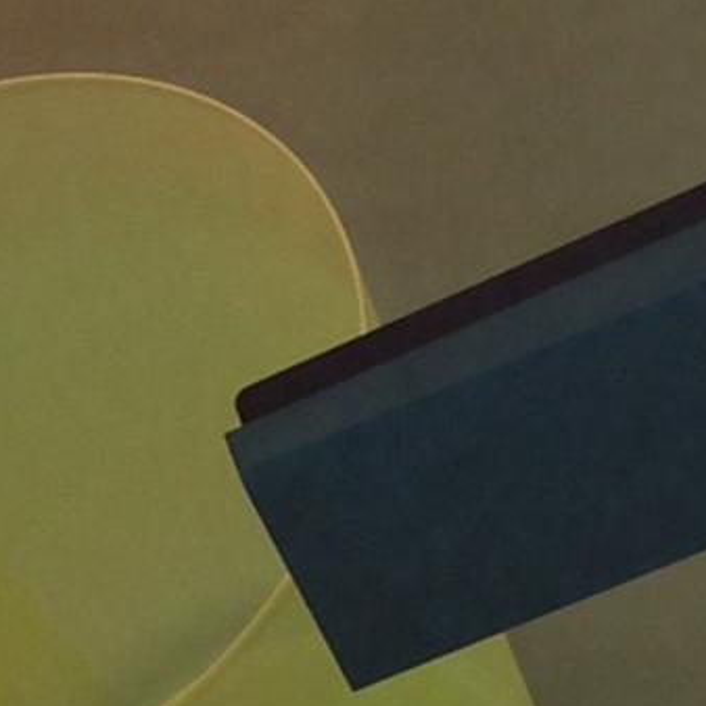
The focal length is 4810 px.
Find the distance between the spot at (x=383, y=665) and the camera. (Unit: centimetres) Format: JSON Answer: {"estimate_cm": 26.8}
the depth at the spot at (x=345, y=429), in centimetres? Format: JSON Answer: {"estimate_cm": 25.4}
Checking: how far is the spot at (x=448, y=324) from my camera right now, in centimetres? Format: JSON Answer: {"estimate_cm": 25.7}
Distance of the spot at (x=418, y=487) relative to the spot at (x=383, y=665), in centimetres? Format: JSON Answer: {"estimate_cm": 1.4}
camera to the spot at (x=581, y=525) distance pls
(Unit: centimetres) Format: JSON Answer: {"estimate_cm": 26.3}
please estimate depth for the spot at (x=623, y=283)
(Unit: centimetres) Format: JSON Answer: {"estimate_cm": 25.4}
